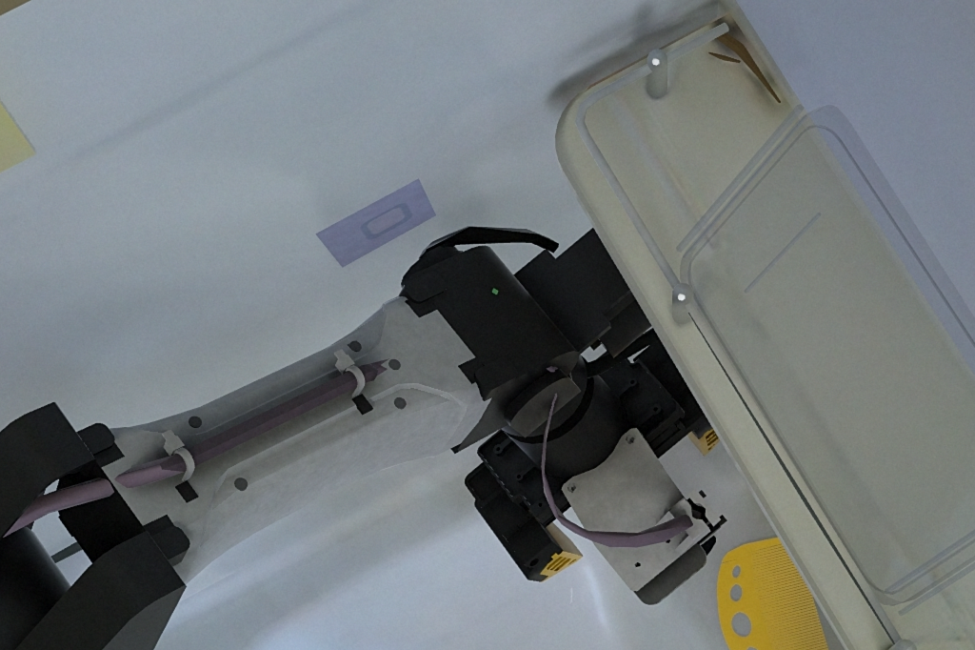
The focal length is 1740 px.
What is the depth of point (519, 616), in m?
1.109
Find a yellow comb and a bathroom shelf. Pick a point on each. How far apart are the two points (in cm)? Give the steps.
Yellow comb: pixel (750, 602), depth ≈ 100.1 cm
Bathroom shelf: pixel (851, 563), depth ≈ 68.5 cm
Difference across the image ≈ 6.4 cm
Depth difference = 100.1 − 68.5 = 31.6 cm
Total distance = √(difference across the image² + depth difference²) = √(6.4² + 31.6²) = 32.2 cm
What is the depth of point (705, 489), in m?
1.027
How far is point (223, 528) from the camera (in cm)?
68.0
